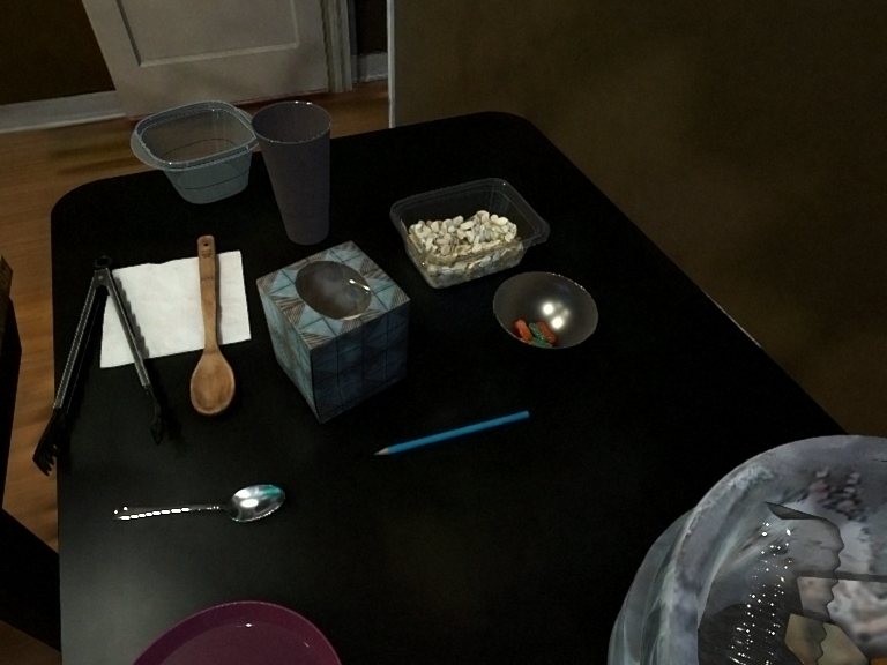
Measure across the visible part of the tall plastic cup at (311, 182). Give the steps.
Real span ≈ 17.3 cm
Edges: (284, 101), (328, 230)
Apparent span = √((328 - 284)² + (230 - 101)²) = 136 px
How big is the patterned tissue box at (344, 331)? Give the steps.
Real span ≈ 16.8 cm
Edges: (305, 258), (377, 393)
Apparent span = √((377 - 305)² + (393 - 258)²) = 153 px
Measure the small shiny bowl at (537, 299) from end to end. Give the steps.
Real span ≈ 12.2 cm
Edges: (494, 315), (597, 315)
Apparent span = 597 - 494 = 103 px
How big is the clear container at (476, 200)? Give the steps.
Real span ≈ 18.4 cm
Edges: (405, 248), (534, 210)
Apparent span = √((534 - 405)² + (248 - 210)²) = 134 px
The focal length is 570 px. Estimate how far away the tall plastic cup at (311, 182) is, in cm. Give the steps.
Distance from the camera = focal length · real span / apparent span = 570 · 17.3 / 136 = 72.5 cm
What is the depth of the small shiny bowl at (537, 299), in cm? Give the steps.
Distance from the camera = focal length · real span / apparent span = 570 · 12.2 / 103 = 67.5 cm
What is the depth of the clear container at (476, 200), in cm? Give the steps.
Distance from the camera = focal length · real span / apparent span = 570 · 18.4 / 134 = 78.3 cm
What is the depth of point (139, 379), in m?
0.647
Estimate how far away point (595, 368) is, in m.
0.695
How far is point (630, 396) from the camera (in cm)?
67.1
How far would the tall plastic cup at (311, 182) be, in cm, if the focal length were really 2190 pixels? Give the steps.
Distance from the camera = focal length · real span / apparent span = 2190 · 17.3 / 136 = 278.6 cm
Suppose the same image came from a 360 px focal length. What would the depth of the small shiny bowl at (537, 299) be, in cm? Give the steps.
Distance from the camera = focal length · real span / apparent span = 360 · 12.2 / 103 = 42.6 cm
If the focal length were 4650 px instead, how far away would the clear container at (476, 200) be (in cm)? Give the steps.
Distance from the camera = focal length · real span / apparent span = 4650 · 18.4 / 134 = 638.5 cm
